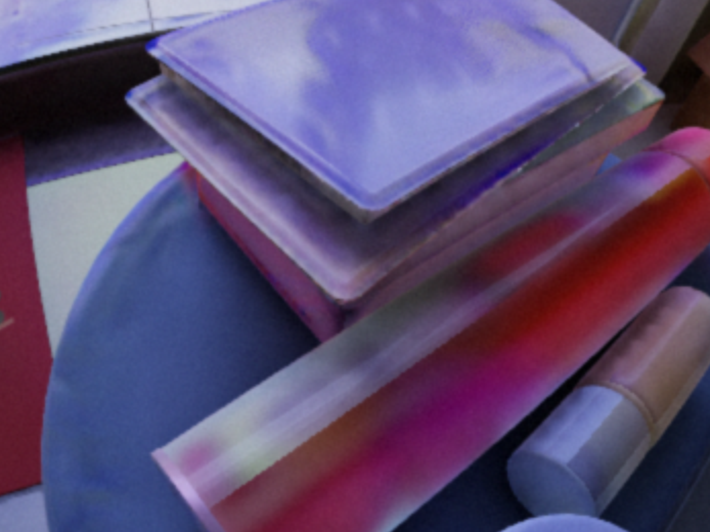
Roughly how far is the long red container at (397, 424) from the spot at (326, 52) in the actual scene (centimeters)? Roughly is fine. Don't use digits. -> eleven centimetres
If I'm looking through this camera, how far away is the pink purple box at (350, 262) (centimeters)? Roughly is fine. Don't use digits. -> fifteen centimetres
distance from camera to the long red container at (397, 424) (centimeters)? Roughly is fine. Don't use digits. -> fourteen centimetres
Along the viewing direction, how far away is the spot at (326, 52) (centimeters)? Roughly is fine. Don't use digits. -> eighteen centimetres
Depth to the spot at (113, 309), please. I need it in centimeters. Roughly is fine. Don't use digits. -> twenty-one centimetres
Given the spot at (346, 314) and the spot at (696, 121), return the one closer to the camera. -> the spot at (346, 314)
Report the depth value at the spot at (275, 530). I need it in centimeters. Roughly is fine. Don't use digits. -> twelve centimetres
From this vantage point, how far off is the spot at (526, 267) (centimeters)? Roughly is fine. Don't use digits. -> seventeen centimetres
